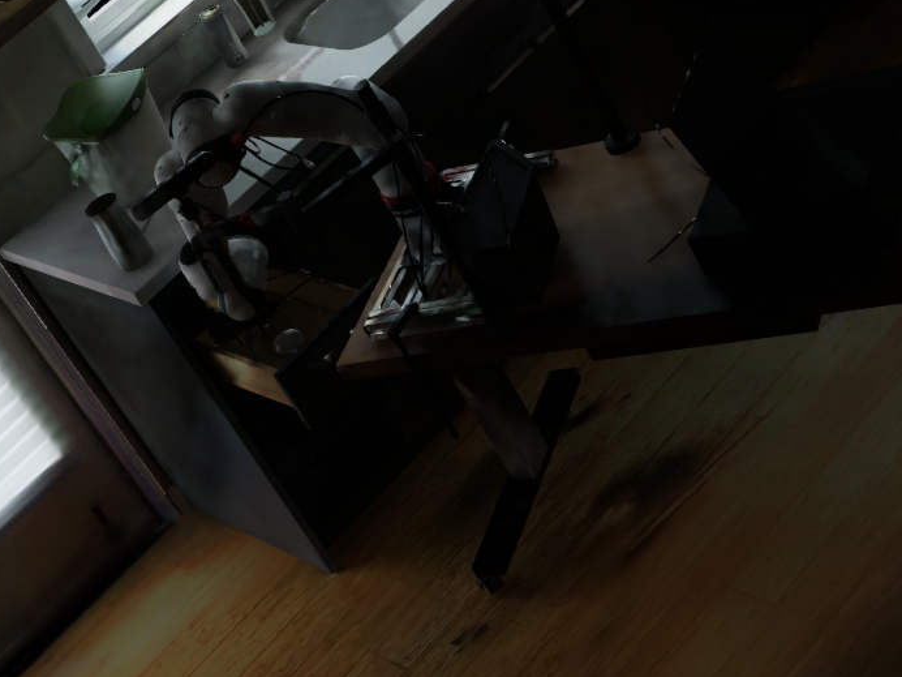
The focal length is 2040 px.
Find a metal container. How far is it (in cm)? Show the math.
Location: (136, 256)
Endpoints: (96, 198), (142, 266)
Span in the image = sqrt((142 - 96)^2 + (266 - 198)^2) = 82 px
True span: about 17.6 cm
Depth = focal length * true span / span in the image = 2040 * 17.6 / 82 = 437.9 cm
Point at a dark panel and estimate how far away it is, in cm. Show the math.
Location: (340, 467)
Endpoints: (293, 501), (386, 412)
Span in the image = sqrt((386 - 293)^2 + (501 - 412)^2) = 129 px
True span: about 31.3 cm
Depth = focal length * true span / span in the image = 2040 * 31.3 / 129 = 495.0 cm
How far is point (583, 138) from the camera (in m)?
5.074
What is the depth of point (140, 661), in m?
4.855
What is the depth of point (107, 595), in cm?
513.0
